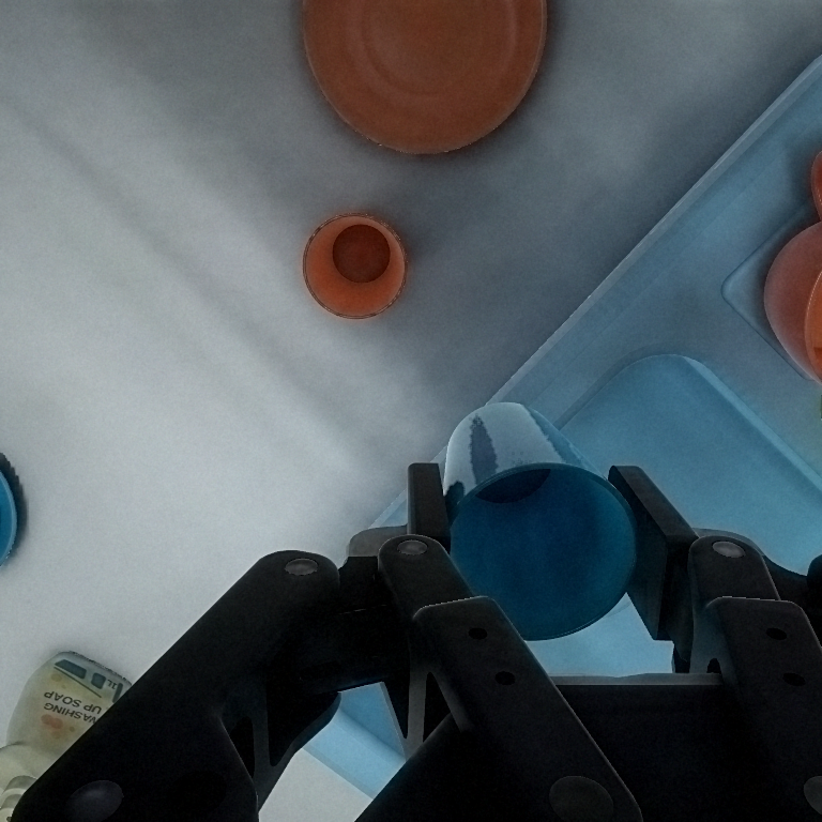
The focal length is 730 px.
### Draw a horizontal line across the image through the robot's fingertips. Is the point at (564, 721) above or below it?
below

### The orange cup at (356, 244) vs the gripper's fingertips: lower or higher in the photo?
higher

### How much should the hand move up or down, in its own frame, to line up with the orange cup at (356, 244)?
3.7 cm up

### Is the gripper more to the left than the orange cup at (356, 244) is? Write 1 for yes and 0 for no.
0

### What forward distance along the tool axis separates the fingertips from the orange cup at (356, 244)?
18.7 cm

